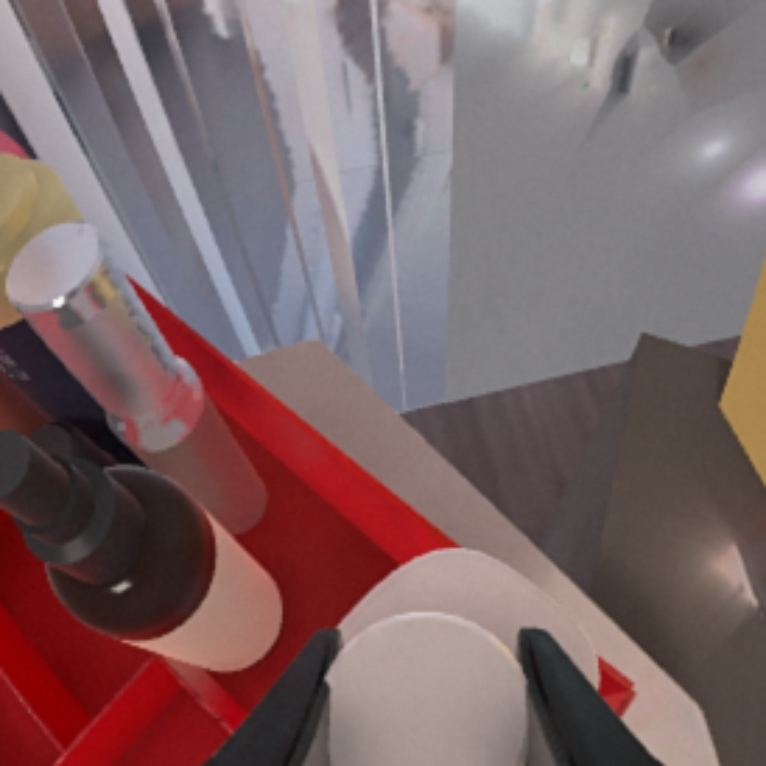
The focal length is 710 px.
How far is it, along the gripper's heading, from the fingertips to the dark bottle located at (155, 608)? Roughly is fine. Reply in plain English.
The remaining forward travel before the fingers are even with the dark bottle located at (155, 608) is 4 centimeters.
Find the left/right offset of the dark bottle located at (155, 608) relative to the tips of the gripper. Roughly is fine. Reply in plain English.
With respect to the gripper tips, the lateral displacement of the dark bottle located at (155, 608) is 6 centimeters left.
